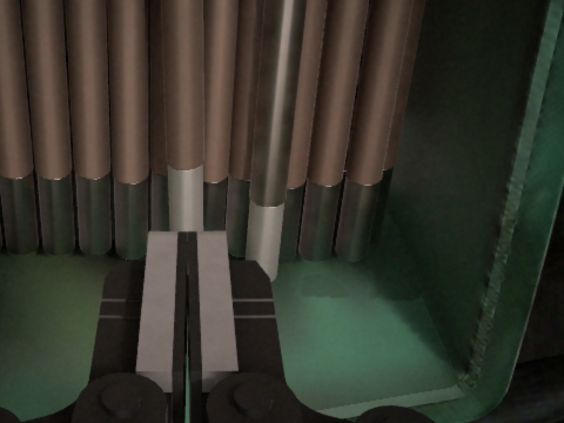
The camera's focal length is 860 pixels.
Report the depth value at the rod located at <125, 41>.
26.6 cm
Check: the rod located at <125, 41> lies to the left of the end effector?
yes
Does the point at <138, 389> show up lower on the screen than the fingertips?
yes
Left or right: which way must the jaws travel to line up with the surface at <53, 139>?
left
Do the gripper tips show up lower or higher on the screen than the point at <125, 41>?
lower
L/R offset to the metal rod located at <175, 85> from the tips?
0.4 cm to the left
